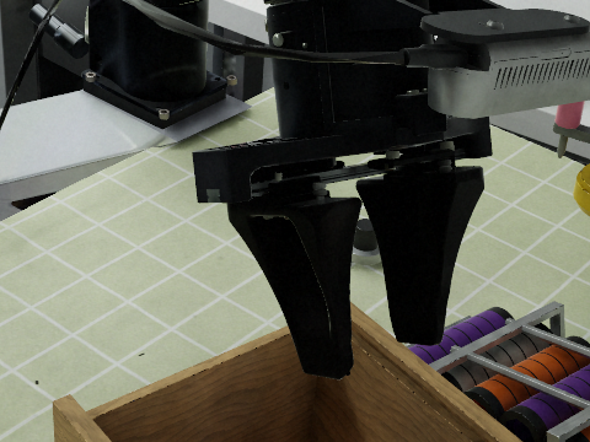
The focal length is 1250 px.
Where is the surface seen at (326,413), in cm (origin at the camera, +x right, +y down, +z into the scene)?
(1.6, 10.1, 65.5)

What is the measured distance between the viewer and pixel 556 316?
0.726 metres

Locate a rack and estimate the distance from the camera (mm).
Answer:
(561, 432), 597 mm

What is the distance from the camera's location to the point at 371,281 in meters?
0.843

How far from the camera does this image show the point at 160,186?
0.926 m

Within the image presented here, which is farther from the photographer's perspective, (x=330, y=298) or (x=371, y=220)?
(x=371, y=220)

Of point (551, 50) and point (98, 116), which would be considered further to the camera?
point (98, 116)

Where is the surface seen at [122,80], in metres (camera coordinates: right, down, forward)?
(-0.138, -0.113, 0.998)

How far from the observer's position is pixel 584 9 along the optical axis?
4.124ft

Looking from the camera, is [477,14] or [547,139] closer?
[477,14]

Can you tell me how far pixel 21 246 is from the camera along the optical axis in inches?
33.48

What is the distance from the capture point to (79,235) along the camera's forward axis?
0.866 meters

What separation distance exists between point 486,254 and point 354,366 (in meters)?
0.284

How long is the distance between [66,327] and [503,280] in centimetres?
29.7

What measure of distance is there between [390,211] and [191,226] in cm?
39.0

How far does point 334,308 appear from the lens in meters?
0.458

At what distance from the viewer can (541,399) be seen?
643 millimetres

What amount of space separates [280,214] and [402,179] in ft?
0.245
